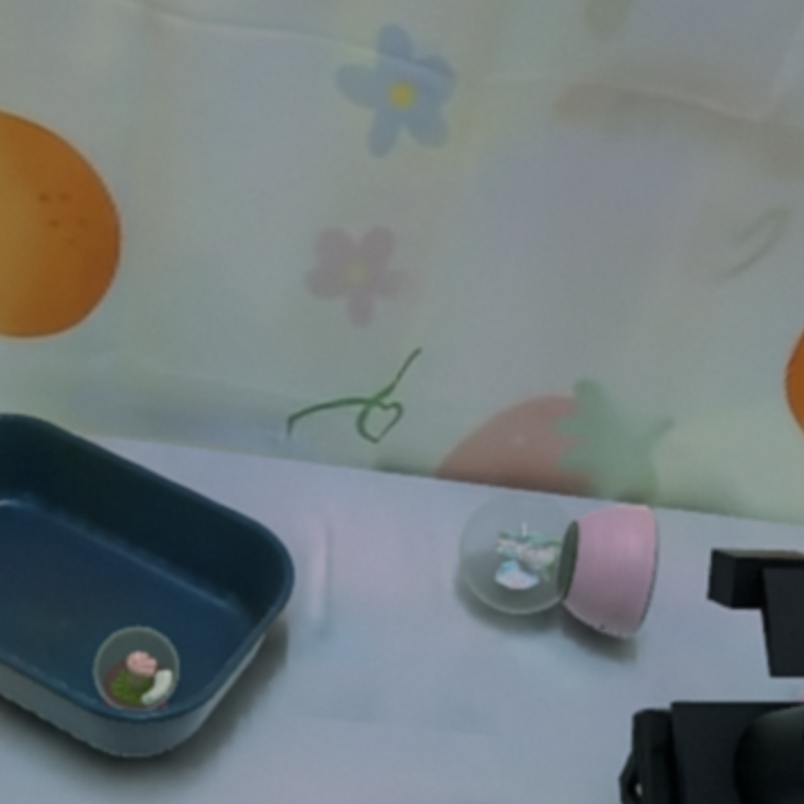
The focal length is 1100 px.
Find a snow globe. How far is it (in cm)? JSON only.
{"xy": [533, 574], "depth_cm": 66.7}
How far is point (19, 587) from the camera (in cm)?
67.5
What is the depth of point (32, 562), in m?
0.69
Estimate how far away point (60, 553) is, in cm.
70.0
